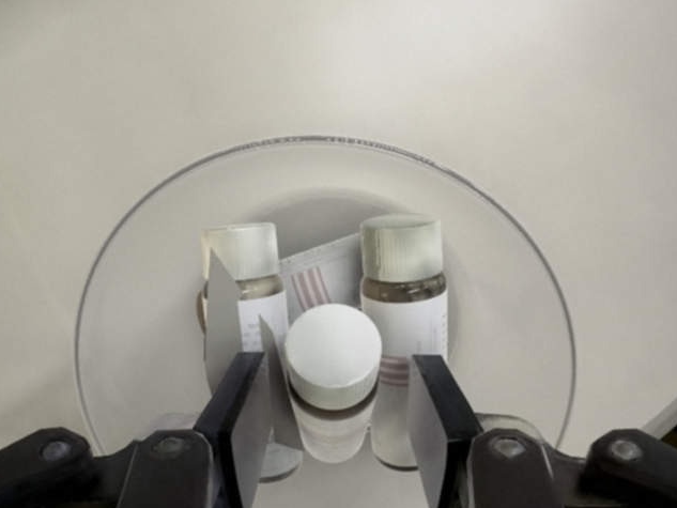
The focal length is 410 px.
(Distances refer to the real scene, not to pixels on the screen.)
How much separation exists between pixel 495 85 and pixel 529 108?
0.054 feet

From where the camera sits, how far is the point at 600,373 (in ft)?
0.512

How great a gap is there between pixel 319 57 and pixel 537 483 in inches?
5.72

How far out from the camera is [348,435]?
0.108 metres

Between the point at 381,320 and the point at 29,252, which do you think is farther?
the point at 29,252

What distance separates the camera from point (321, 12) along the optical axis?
139mm

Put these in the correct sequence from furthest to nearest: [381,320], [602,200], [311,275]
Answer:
[602,200] → [311,275] → [381,320]

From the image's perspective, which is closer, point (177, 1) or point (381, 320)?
point (381, 320)

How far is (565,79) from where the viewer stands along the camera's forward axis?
0.141m

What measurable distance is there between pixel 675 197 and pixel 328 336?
0.174 meters

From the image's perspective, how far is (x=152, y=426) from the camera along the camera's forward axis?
66mm

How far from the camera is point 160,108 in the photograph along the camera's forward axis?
143mm

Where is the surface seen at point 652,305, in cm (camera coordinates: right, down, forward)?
(14.6, 2.4, 15.2)

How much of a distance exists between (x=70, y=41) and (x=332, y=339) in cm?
17.1

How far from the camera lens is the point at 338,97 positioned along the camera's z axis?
0.469 ft

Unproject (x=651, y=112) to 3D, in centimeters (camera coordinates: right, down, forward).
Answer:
(14.1, -6.4, 14.1)

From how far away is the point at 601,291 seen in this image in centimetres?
15.1
